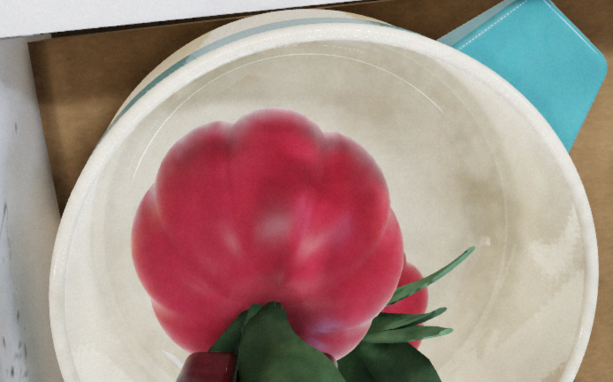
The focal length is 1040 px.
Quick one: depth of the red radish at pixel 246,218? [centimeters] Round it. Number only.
14

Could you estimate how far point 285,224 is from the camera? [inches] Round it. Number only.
6

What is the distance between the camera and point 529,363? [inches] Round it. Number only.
10

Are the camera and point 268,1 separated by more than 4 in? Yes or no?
yes

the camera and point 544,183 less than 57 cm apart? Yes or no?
yes

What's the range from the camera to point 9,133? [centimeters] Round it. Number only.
24

